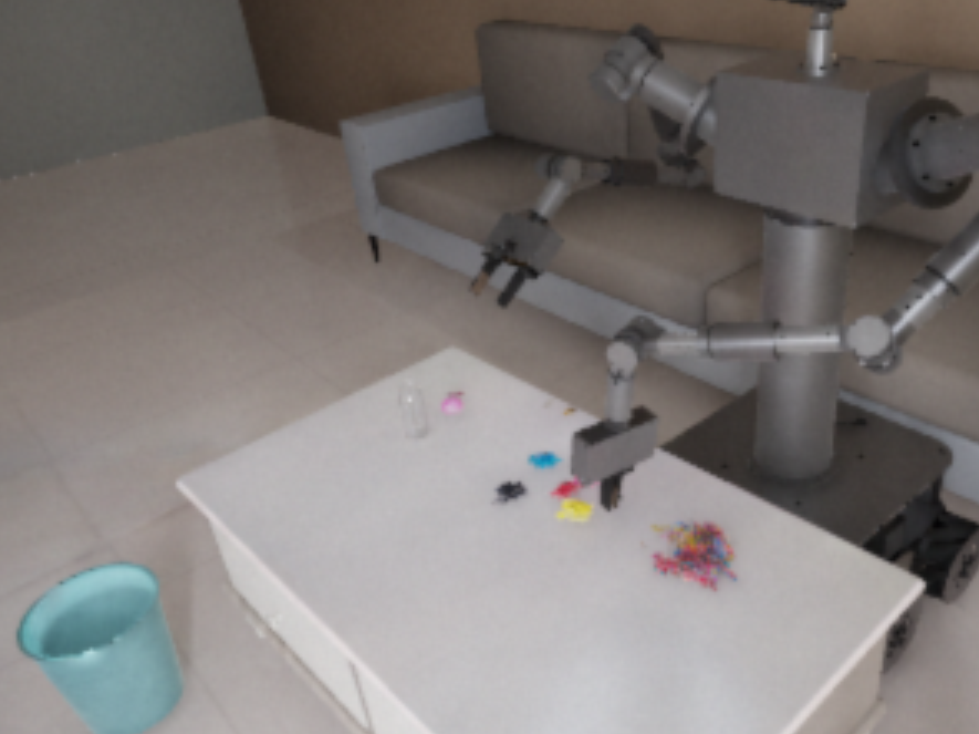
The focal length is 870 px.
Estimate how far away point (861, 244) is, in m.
2.419
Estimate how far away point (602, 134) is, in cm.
315.8
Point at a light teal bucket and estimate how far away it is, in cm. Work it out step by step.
Position in the image: (117, 689)
Edges: (60, 581), (172, 710)
Size in the image = √((172 - 60)² + (710 - 581)²) = 171 px
Real size ≈ 34.2 cm
Depth = focal length · real size / size in the image = 870 · 34.2 / 171 = 174.0 cm
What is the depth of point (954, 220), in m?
2.283
